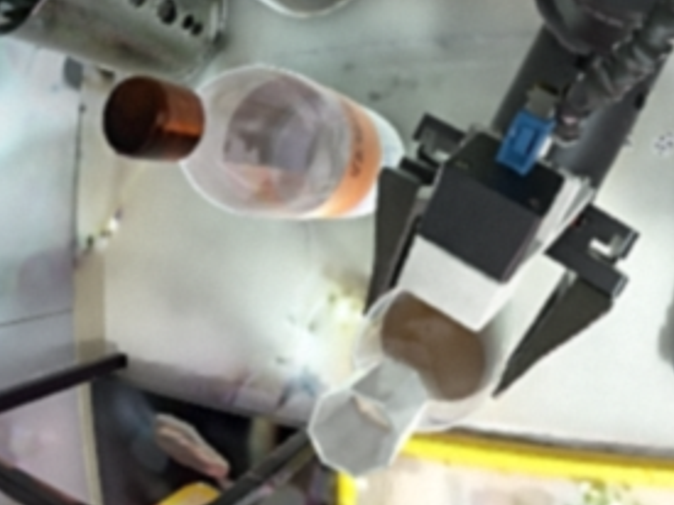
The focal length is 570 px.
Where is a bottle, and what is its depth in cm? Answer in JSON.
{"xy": [310, 160], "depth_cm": 22.3}
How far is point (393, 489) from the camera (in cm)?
35.5
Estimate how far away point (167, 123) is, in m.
0.160
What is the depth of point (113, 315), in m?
0.438
